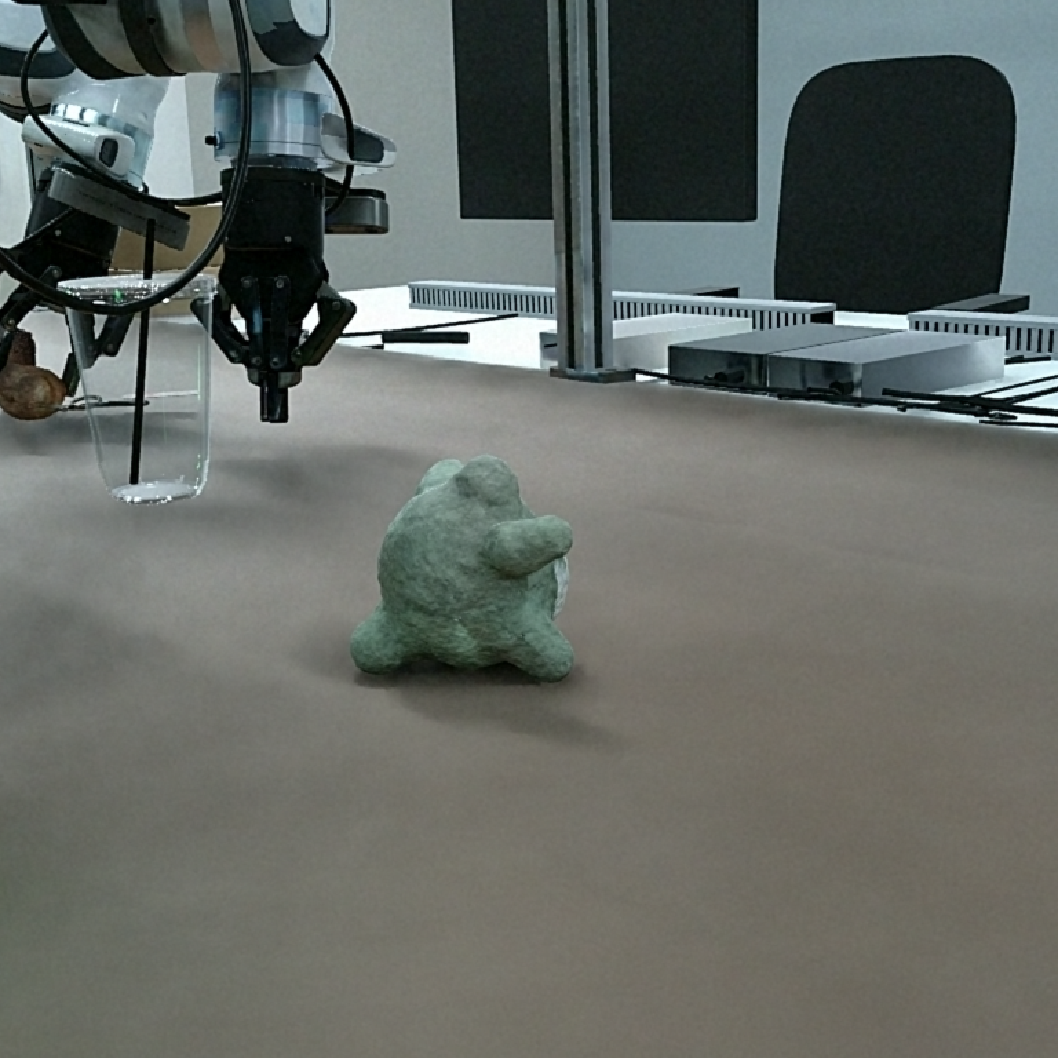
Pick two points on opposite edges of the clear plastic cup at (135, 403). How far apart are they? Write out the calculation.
True span ≈ 7.9 cm
Edge pixels: (86, 408), (210, 397)
Span in pixels = √((210 - 86)² + (408 - 397)²) = 124 px
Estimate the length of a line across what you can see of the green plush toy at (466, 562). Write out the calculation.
True span ≈ 8.9 cm
Edge pixels: (461, 667), (471, 458)
Span in pixels = √((471 - 461)² + (667 - 458)²) = 209 px
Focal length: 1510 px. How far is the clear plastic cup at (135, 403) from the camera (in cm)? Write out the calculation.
Depth = focal length · true span / span in pixels = 1510 · 7.9 / 124 = 96.2 cm
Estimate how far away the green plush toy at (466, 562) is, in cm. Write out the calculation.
Depth = focal length · true span / span in pixels = 1510 · 8.9 / 209 = 64.3 cm
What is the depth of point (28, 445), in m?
1.229
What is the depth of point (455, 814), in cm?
50.9
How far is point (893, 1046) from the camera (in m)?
0.370
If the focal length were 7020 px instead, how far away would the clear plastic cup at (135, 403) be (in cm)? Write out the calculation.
Depth = focal length · true span / span in pixels = 7020 · 7.9 / 124 = 447.2 cm
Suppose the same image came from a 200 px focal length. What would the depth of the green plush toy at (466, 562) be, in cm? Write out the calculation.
Depth = focal length · true span / span in pixels = 200 · 8.9 / 209 = 8.5 cm
